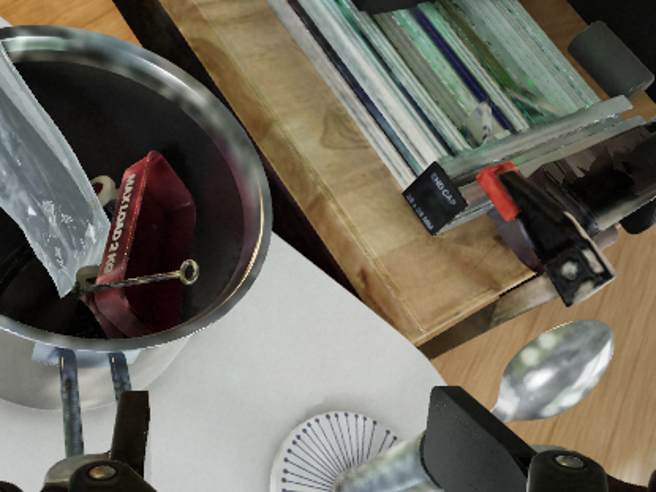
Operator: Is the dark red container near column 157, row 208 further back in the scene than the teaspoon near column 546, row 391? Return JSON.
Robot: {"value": true}
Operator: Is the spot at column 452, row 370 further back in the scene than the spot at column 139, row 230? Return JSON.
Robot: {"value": true}
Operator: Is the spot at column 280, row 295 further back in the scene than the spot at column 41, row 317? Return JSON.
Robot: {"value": true}
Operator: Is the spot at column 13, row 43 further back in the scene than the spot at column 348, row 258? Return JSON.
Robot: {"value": false}
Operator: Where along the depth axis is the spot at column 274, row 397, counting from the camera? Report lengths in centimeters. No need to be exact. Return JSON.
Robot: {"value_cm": 39}
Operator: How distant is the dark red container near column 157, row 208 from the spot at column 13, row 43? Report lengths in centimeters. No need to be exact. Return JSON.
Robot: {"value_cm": 11}
